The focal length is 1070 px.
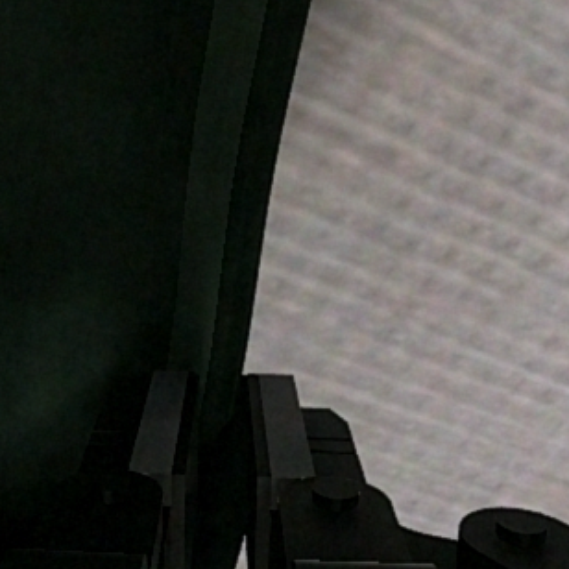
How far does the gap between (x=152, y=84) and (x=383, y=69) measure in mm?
91

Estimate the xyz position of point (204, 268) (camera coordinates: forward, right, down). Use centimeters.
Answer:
(14.5, -1.1, -0.2)

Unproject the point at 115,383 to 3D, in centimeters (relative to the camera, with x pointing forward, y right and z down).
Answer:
(16.4, -2.6, 1.5)

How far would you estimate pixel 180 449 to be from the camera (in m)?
0.130

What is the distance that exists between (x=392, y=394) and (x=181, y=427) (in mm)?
145

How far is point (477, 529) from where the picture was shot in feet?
0.370

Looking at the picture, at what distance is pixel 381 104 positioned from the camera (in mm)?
221

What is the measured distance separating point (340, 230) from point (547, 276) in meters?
0.057

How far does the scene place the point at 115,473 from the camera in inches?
4.60

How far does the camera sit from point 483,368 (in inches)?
10.92

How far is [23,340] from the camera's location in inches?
6.12

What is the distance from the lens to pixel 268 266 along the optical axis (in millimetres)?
239

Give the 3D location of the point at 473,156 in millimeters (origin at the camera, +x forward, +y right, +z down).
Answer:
(235, 41, -28)

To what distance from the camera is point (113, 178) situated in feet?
0.464

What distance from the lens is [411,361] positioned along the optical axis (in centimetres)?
26.9

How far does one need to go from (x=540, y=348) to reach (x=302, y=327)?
6.5 cm
